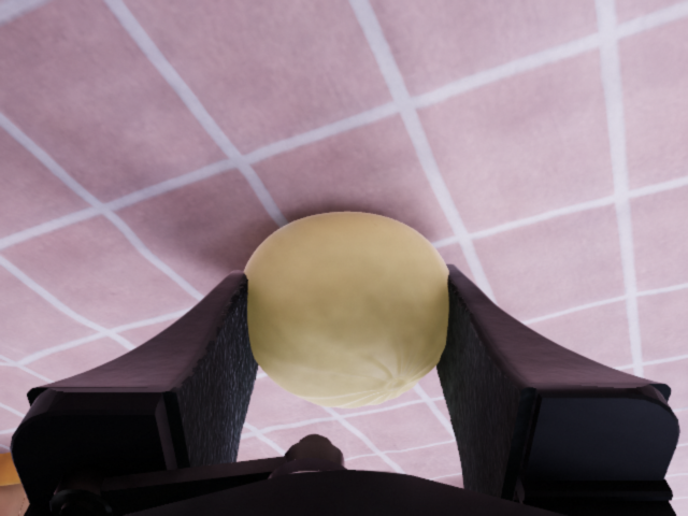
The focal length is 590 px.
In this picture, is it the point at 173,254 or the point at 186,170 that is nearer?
the point at 186,170

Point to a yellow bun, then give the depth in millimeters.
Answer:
[340,339], 128 millimeters

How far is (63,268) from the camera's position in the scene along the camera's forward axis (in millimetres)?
163

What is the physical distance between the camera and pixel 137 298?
0.175m

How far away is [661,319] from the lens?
18.7 cm

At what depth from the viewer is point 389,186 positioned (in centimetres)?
13.8

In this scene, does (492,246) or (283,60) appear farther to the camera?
(492,246)

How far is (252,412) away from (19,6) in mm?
179

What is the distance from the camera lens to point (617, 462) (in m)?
0.089

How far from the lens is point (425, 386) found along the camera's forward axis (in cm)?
22.4

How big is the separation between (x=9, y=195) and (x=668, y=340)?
201 mm

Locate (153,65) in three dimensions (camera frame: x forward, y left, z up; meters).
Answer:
(0.113, 0.037, 0.037)

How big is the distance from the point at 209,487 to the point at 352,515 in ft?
0.086

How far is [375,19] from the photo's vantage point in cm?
10.5

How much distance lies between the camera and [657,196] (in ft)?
0.465

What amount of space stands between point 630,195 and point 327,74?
0.262ft

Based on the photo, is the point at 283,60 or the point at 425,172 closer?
the point at 283,60

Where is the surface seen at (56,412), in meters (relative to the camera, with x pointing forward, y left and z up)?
(0.081, 0.040, -0.021)
